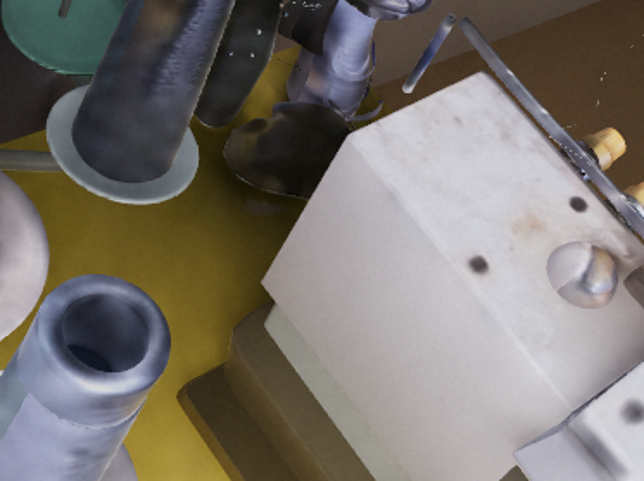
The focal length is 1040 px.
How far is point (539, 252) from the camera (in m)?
0.480
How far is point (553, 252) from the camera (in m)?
0.478
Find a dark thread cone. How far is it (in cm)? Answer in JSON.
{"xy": [147, 90], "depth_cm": 54.5}
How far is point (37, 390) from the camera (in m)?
0.327
